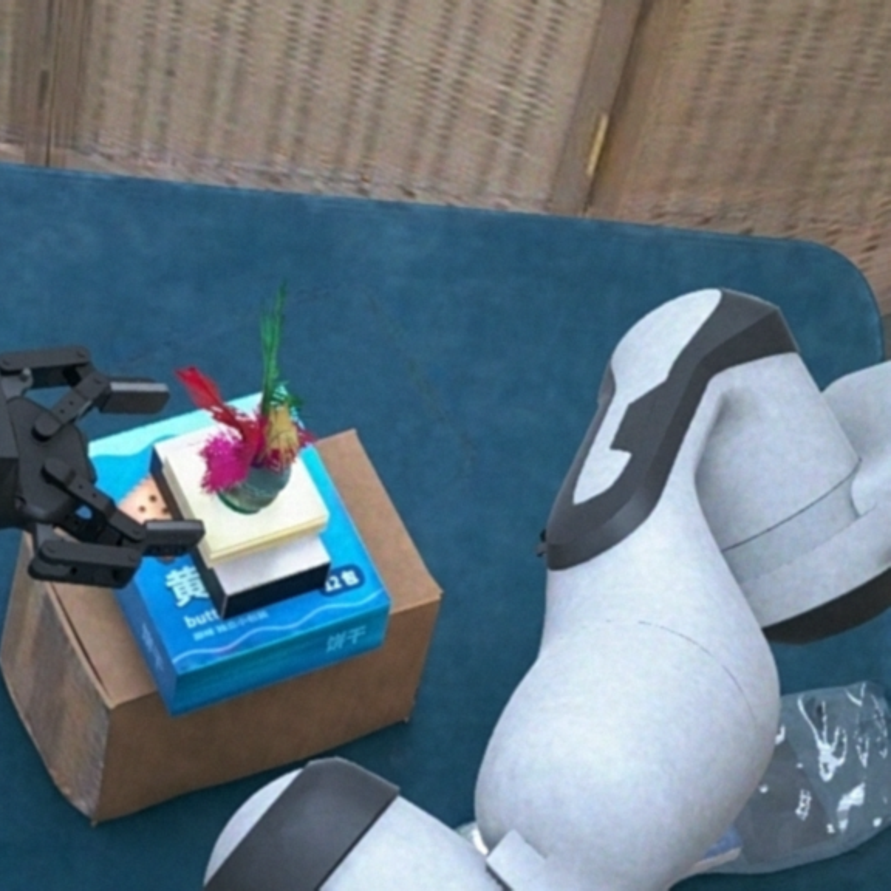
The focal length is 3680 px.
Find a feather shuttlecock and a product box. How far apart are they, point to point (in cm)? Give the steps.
Feather shuttlecock: pixel (259, 480), depth ≈ 210.7 cm
Product box: pixel (226, 591), depth ≈ 212.0 cm
Gap in the image plane ≈ 6.7 cm
Depth gap = 212.0 - 210.7 = 1.3 cm
Straight-line distance = sqrt(gap in the image plane^2 + depth gap^2) = sqrt(6.7^2 + 1.3^2) = 6.8 cm
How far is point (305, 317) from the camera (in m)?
2.520
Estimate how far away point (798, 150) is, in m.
3.116
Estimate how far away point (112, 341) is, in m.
2.490
